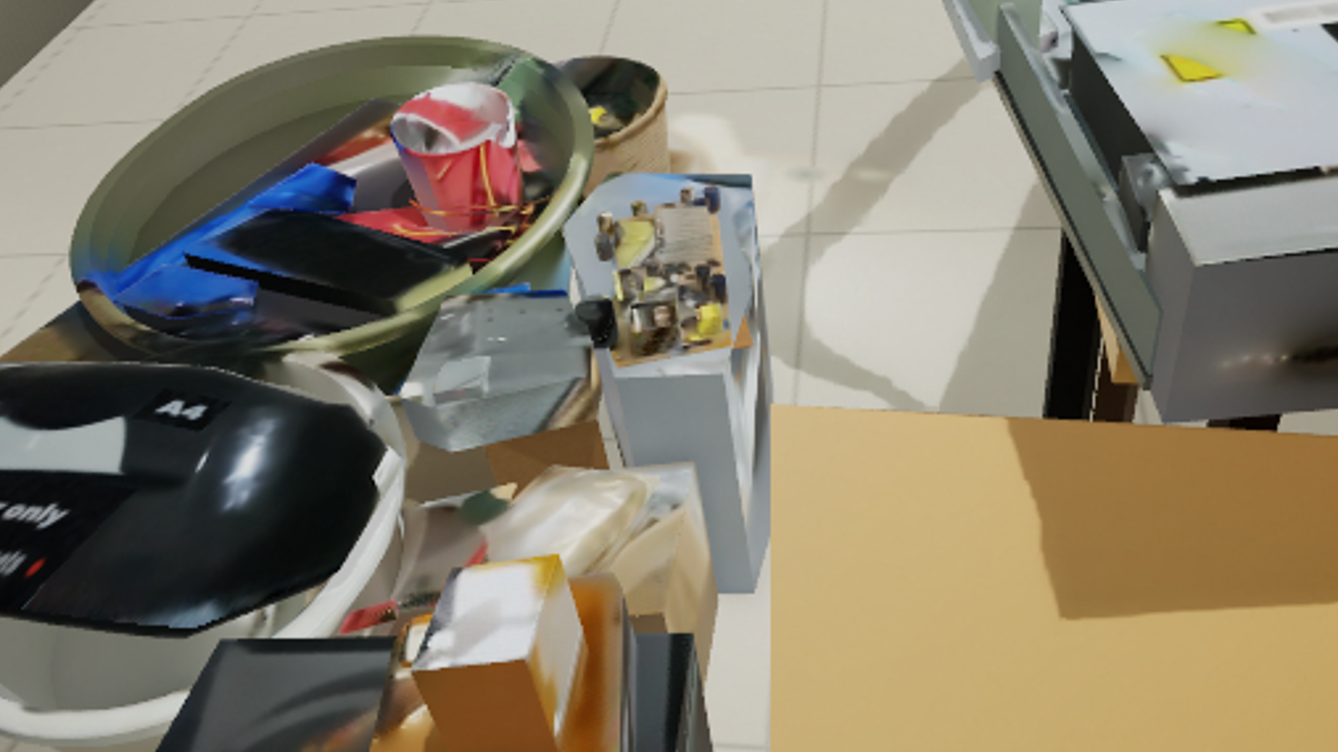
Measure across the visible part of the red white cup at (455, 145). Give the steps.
Actual size: about 12.7 cm
Endpoints: (445, 85), (471, 231)
Apparent size = sqrt((471 - 445)^2 + (231 - 85)^2) = 148 px
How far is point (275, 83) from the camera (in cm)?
119.5
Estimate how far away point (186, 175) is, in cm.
116.0
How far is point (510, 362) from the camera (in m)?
0.793
